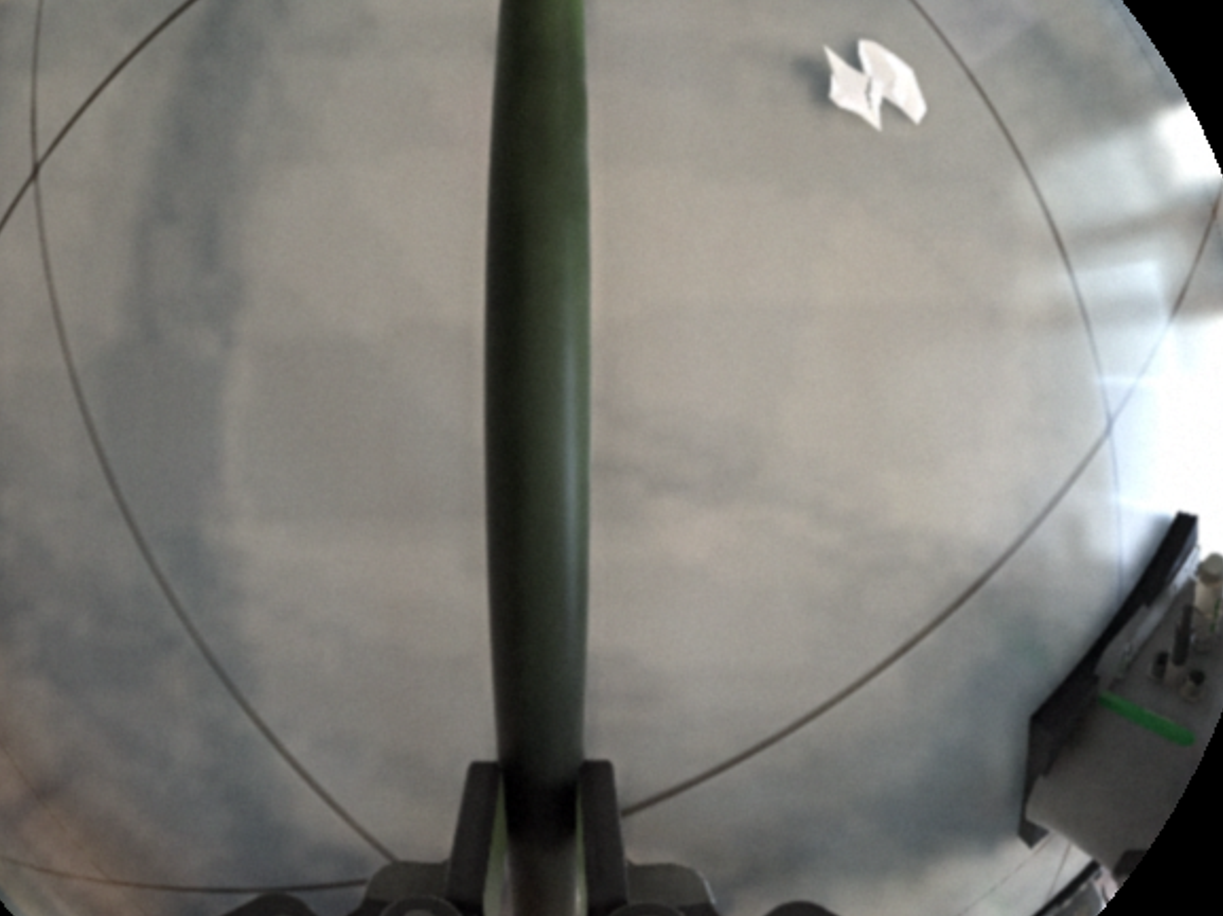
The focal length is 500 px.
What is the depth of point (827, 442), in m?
0.138
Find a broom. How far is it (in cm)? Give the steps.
Location: (554, 622)
Edges: (483, 443), (591, 443)
Size in the image = 591 - 483 = 108 px
Actual size ≈ 1.7 cm
Depth = focal length * actual size / size in the image = 500 * 1.7 / 108 = 7.9 cm
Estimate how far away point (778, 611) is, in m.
0.144
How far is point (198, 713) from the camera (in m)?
0.154
